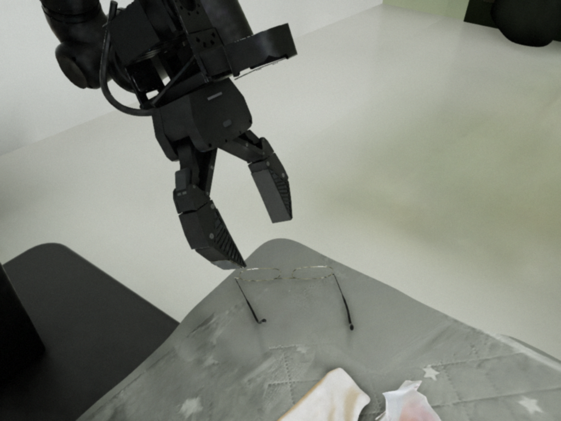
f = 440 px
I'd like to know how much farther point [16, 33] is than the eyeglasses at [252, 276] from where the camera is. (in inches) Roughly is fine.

About 49 inches

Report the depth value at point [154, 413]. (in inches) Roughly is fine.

About 21 inches

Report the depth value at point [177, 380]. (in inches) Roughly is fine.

About 22 inches

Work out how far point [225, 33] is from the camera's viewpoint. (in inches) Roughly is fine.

About 18 inches

